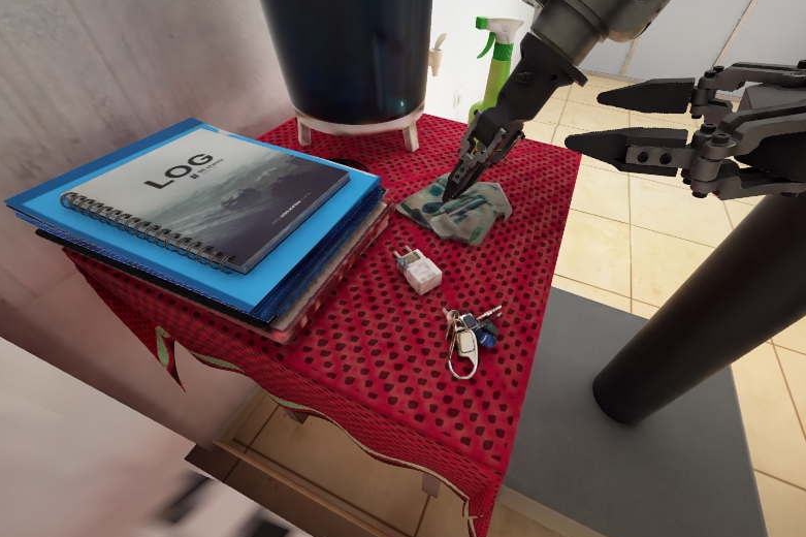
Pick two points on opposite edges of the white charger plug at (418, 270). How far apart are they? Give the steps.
True span ~ 5.3 cm
Opposite edges: (406, 255), (433, 288)
Span in pixels = sqrt((433 - 406)**2 + (288 - 255)**2) = 43 px
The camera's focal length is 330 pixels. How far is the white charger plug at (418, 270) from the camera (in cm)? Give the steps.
Depth = focal length * true span / span in pixels = 330 * 5.3 / 43 = 40.7 cm
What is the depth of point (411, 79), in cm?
52.1
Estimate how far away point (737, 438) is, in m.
0.752
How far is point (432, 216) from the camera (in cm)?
48.0
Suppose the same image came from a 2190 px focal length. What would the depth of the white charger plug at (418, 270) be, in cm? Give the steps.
Depth = focal length * true span / span in pixels = 2190 * 5.3 / 43 = 269.9 cm
